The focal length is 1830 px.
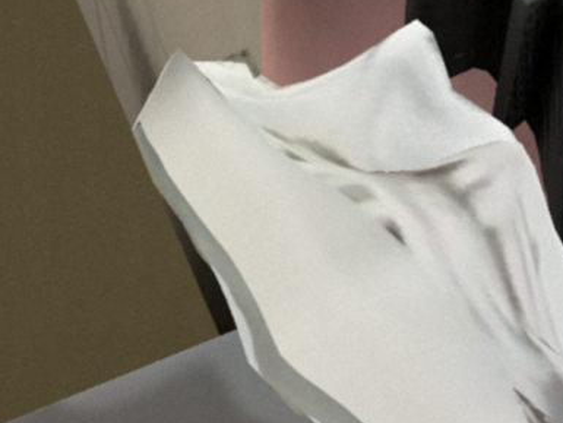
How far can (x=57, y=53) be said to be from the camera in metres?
0.988

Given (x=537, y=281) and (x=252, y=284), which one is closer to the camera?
(x=252, y=284)

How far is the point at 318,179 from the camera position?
332 mm

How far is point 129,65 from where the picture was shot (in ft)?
3.873

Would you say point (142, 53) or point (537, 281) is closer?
point (537, 281)

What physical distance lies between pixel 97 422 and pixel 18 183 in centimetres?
54.4

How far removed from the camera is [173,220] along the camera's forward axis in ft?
4.126

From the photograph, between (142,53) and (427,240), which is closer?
(427,240)

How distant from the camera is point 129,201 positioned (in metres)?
0.955

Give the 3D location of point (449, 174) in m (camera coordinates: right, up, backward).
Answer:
(0.032, 0.007, -0.345)

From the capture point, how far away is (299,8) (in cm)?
48.5

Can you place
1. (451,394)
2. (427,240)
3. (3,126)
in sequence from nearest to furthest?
1. (451,394)
2. (427,240)
3. (3,126)

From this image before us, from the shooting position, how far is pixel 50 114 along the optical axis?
974 mm

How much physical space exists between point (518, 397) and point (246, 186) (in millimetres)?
60

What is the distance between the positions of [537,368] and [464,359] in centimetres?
1.8

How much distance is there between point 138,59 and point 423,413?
0.820 metres

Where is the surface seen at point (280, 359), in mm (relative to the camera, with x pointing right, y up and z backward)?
(0, -26, -321)

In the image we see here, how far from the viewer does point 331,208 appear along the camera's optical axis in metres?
0.326

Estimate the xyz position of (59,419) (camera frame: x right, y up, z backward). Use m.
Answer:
(-0.052, -0.048, -0.428)

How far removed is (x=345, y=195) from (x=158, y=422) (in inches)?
4.59

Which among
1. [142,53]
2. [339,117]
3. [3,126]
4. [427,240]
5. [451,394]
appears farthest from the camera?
[142,53]

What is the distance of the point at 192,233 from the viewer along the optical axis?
333mm

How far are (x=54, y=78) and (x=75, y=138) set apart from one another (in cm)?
3.7
